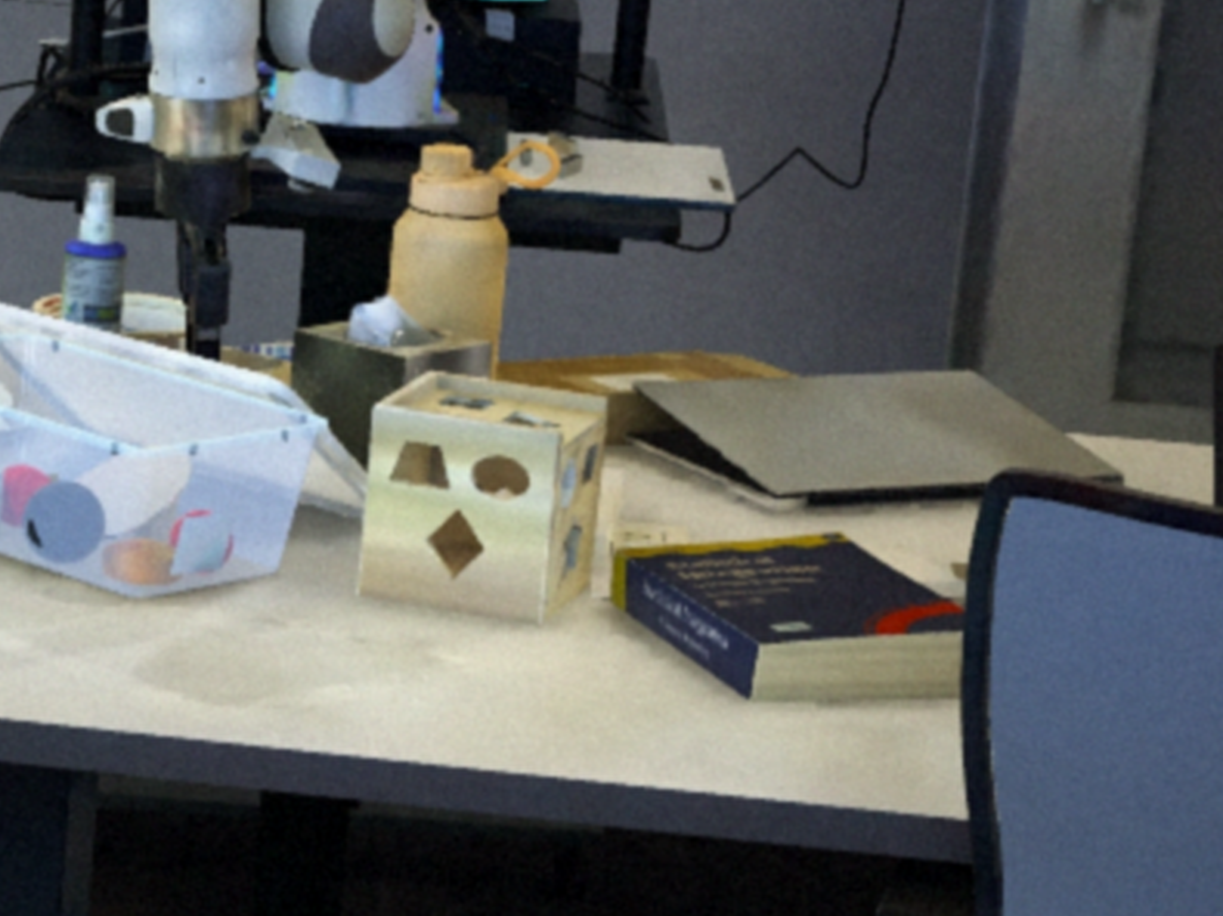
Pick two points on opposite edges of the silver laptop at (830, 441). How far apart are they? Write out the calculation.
Actual size ≈ 36.1 cm
Opposite edges: (641, 449), (1061, 432)
Apparent size = sqrt((1061 - 641)^2 + (449 - 432)^2) = 420 px
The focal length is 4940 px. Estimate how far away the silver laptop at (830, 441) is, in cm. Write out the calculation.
Depth = focal length * actual size / apparent size = 4940 * 36.1 / 420 = 424.6 cm
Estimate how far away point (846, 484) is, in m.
3.91
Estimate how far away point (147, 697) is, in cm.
324.6
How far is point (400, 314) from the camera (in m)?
3.77
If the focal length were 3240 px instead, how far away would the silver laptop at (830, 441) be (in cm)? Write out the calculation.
Depth = focal length * actual size / apparent size = 3240 * 36.1 / 420 = 278.5 cm
